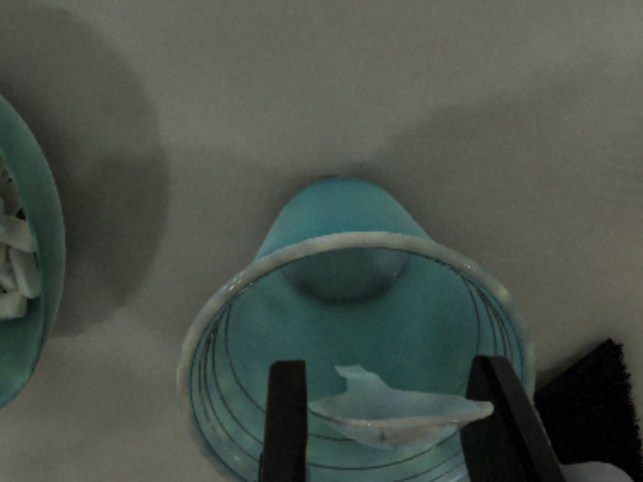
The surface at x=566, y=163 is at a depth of 9 inches.
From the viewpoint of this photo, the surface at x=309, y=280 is 10 inches away.
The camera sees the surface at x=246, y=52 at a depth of 8 inches.
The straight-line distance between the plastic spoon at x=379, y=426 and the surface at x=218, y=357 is 4 inches.
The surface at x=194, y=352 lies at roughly 5 inches from the camera.
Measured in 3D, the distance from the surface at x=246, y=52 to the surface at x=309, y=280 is 4 inches.
